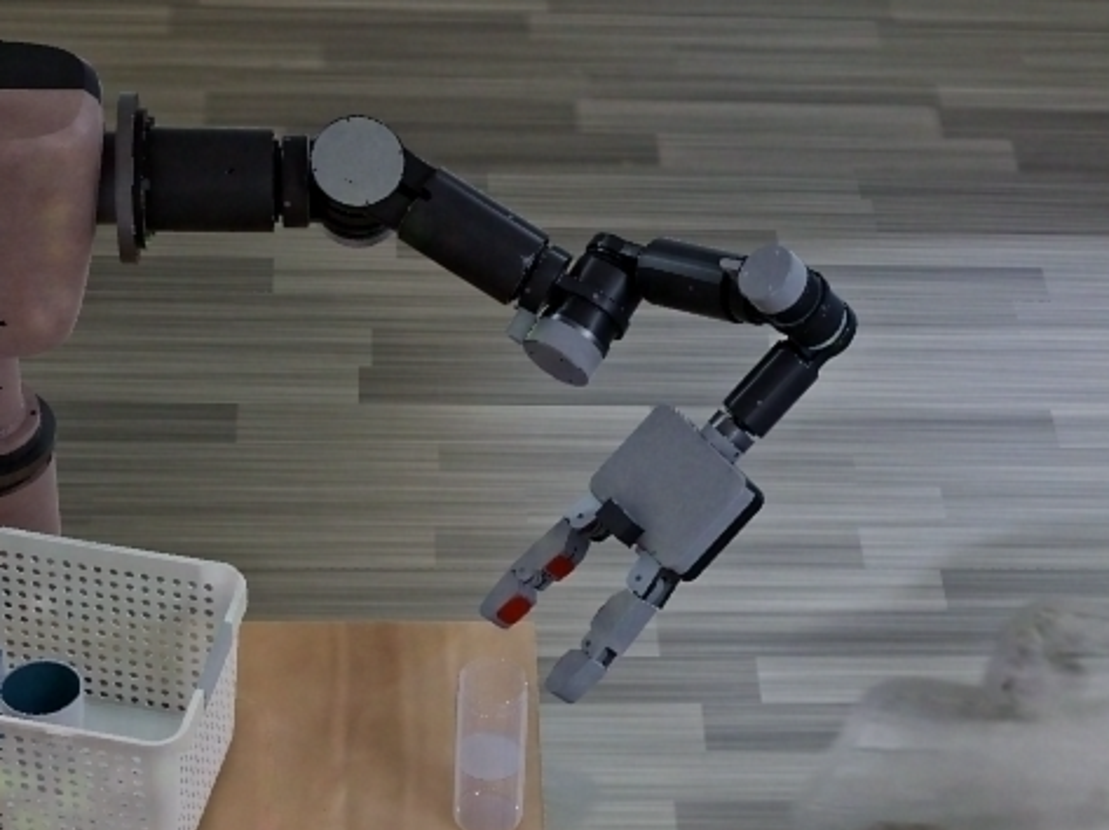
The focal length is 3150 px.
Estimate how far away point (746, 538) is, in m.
4.577
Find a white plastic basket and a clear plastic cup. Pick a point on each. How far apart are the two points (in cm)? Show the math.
White plastic basket: at (141, 821), depth ≈ 293.5 cm
Clear plastic cup: at (479, 702), depth ≈ 295.8 cm
Offset in the image plane ≈ 33.2 cm
Depth offset = 295.8 − 293.5 = 2.3 cm
Distance = √(offset in the image plane² + depth offset²) = √(33.2² + 2.3²) = 33.3 cm
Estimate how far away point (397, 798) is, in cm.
311.3
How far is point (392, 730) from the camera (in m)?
3.183
